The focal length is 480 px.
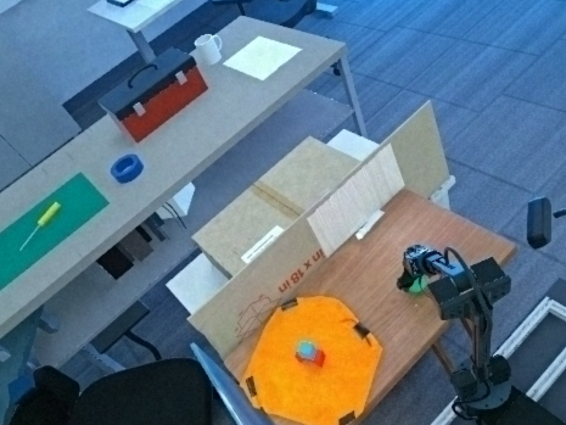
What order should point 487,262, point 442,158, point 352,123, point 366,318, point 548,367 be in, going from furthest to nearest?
point 352,123, point 442,158, point 366,318, point 548,367, point 487,262

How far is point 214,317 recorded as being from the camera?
108.3 cm

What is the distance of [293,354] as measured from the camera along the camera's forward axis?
1080 millimetres

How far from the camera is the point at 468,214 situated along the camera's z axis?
2019 millimetres

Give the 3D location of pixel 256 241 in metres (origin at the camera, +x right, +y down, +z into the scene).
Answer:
(-0.074, 0.083, 1.324)

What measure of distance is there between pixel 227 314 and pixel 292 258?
207 mm

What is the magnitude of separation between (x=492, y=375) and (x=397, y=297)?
1.011 ft

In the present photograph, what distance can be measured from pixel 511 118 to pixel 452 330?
1166 millimetres

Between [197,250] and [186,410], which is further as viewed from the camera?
[197,250]

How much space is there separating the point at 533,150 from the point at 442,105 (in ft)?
1.864

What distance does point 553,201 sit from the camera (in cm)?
192.2

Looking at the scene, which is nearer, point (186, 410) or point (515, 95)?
point (186, 410)

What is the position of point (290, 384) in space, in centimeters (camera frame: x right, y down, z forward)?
(1.6, 38.0, 103.5)

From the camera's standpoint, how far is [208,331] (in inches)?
42.80

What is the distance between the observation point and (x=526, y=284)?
1730mm

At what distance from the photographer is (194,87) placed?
6.197ft

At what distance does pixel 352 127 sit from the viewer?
2.663 meters
